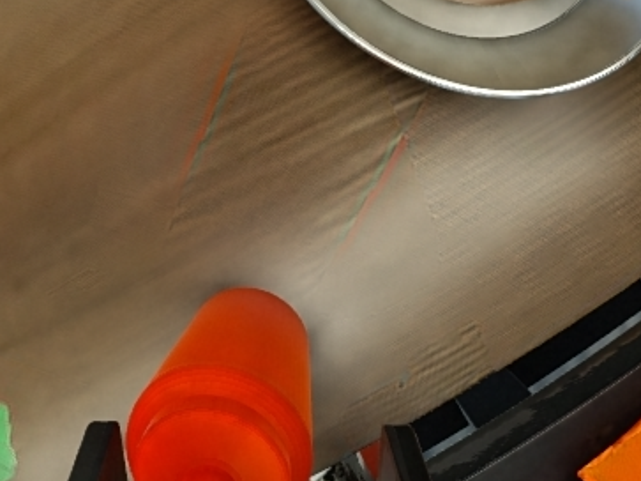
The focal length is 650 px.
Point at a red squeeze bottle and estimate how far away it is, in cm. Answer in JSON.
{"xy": [265, 356], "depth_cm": 13.4}
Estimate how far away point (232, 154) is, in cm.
19.2
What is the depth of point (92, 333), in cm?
20.2
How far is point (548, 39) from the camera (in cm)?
17.7
